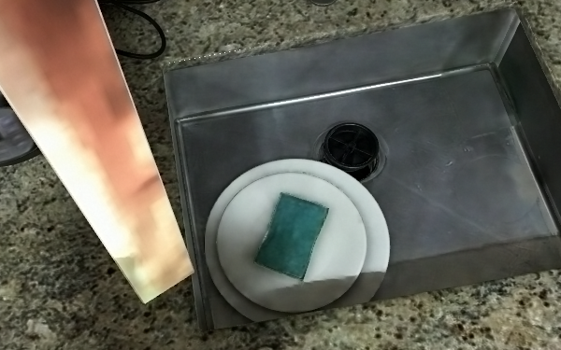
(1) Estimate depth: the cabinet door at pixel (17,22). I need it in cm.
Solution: 9.1
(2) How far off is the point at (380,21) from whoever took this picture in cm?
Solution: 99.5
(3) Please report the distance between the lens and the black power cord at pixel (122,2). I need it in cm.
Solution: 99.6
